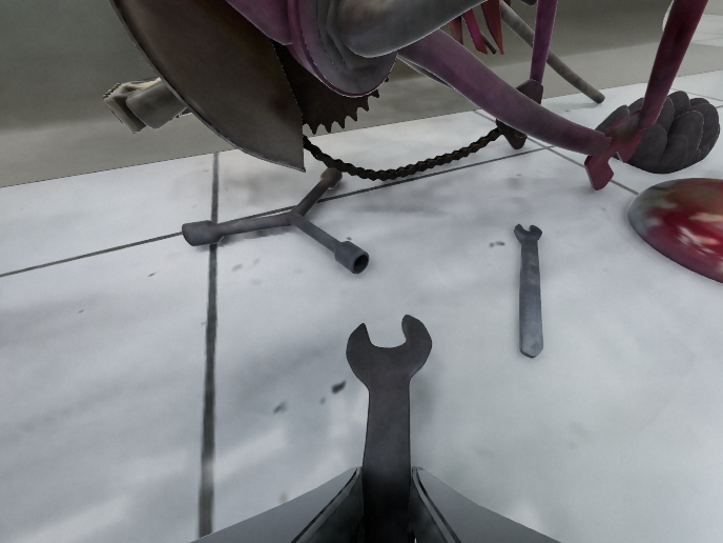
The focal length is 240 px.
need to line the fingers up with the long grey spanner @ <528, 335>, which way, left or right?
I'm going with right.

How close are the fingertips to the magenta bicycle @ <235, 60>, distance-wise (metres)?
Distance is 0.228 m.

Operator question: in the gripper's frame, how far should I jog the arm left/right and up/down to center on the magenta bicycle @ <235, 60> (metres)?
Move 0.089 m to the left and 0.203 m up.

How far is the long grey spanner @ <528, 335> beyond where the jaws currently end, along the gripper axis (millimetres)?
Around 73 mm to go.

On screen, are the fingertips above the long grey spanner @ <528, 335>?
No.

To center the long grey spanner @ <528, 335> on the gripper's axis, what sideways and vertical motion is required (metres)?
The alignment correction needed for the long grey spanner @ <528, 335> in gripper coordinates is 0.085 m to the right and 0.041 m up.

